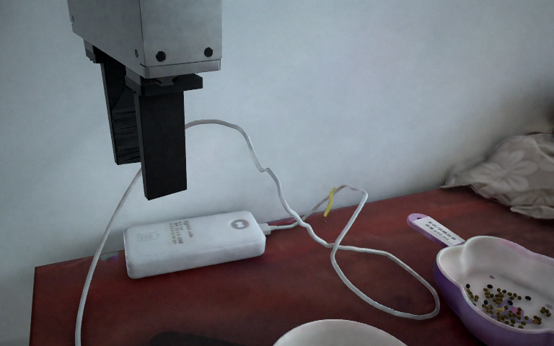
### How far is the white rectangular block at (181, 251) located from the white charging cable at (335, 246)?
Approximately 16.0 cm

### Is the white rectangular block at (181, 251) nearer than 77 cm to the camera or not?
Yes

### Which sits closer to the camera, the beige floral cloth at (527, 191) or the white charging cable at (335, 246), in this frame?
The white charging cable

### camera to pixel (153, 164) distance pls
Approximately 27.0 cm

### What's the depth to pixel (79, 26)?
Approximately 28.4 cm

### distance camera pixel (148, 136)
Approximately 25.9 cm

